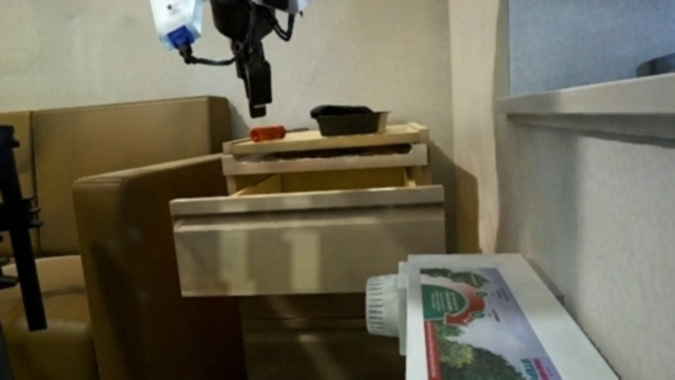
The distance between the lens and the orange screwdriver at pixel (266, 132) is 90 cm.
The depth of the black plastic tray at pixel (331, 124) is 87 cm.
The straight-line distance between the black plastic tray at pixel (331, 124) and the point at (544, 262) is 53 cm.
